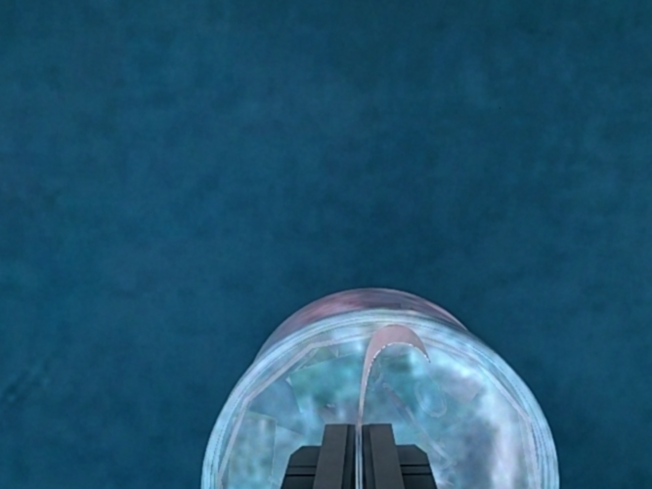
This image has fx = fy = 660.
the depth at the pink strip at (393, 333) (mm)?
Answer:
about 147 millimeters
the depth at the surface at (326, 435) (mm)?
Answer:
about 140 millimeters
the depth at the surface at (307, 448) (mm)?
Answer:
about 144 millimeters
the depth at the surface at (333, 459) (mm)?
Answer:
about 128 millimeters
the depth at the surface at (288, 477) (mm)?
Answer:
about 130 millimeters
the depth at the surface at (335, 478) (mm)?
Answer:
about 119 millimeters
